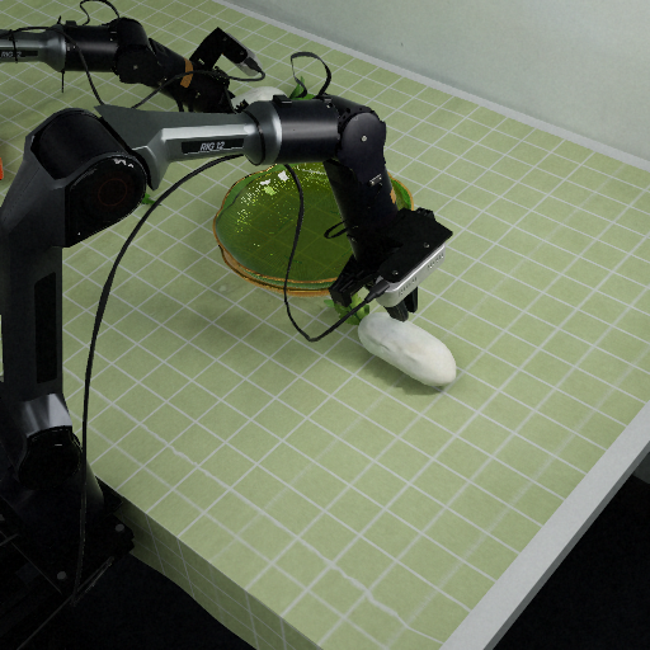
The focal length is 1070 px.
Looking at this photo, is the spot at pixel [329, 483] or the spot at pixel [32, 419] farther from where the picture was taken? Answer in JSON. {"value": "spot at pixel [329, 483]"}
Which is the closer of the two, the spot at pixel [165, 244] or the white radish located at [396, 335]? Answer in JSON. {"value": "white radish located at [396, 335]"}
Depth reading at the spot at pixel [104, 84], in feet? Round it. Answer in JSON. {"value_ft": 5}
